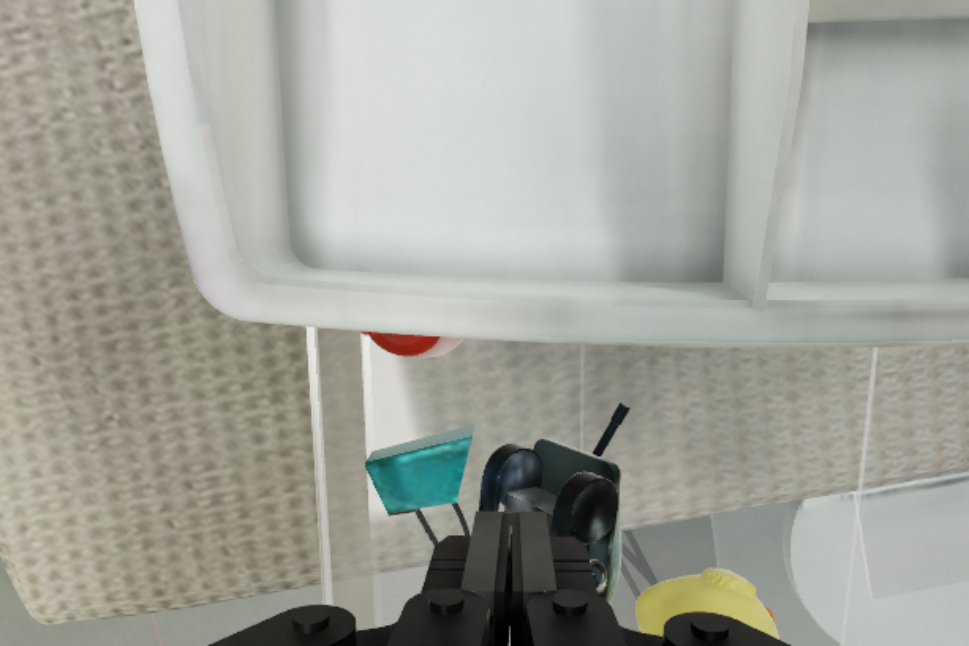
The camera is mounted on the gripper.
gripper centering move for the spot at [598, 16] (cm; use signs: + is right and up): +1.5, +9.9
finger alignment to the spot at [493, 35] (cm; positive means right and up): -0.4, +9.6
claw tip to the teal binder clip distance (cm): 6.6
tool tip to the spot at [493, 35] along axis (cm): 1.4
the spot at [598, 16] along-axis offset from fingertips (cm): 1.4
